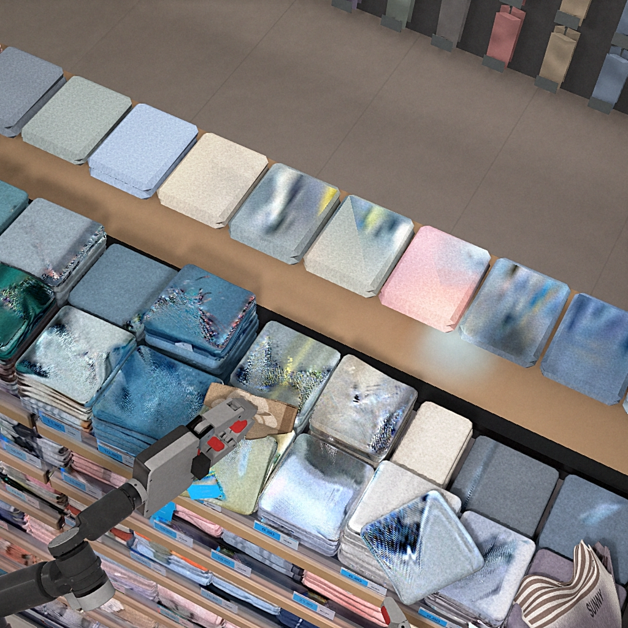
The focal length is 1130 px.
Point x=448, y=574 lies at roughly 6.6 ft from the camera.
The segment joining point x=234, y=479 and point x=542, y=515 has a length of 2.0 ft.
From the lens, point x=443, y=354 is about 8.1 ft away.
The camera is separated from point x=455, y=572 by 6.6 ft.
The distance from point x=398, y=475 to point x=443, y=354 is 1.3 ft.
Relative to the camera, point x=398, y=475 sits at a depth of 7.0 ft.
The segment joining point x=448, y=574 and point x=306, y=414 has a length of 1.4 ft.
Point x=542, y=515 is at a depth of 7.3 ft.
